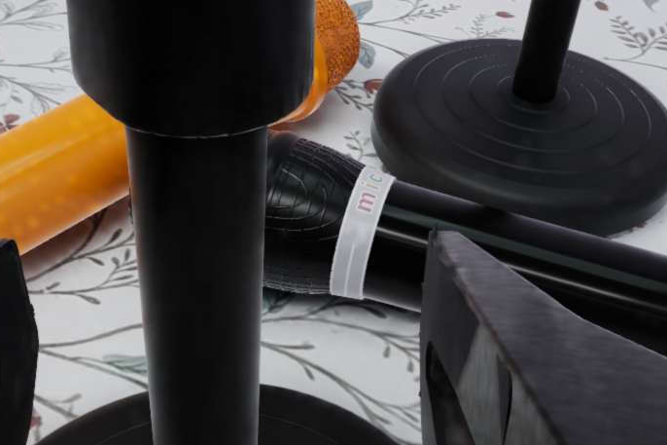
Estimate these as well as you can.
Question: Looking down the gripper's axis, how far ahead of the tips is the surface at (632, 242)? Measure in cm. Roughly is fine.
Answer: 16 cm

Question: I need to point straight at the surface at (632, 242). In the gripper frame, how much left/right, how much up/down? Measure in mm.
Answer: Right by 109 mm and down by 92 mm

